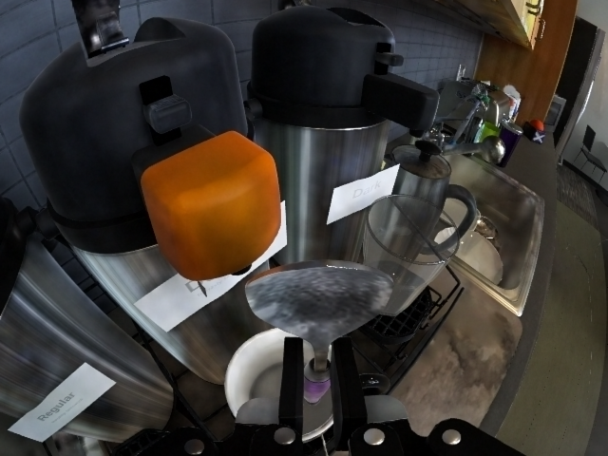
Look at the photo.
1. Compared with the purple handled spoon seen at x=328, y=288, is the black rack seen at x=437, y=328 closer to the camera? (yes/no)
no
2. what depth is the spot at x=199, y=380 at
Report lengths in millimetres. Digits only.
330
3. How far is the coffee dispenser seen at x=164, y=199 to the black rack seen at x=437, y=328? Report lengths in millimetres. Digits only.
321
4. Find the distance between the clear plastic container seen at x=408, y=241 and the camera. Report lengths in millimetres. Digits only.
300
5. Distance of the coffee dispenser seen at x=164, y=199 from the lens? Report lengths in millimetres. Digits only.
65
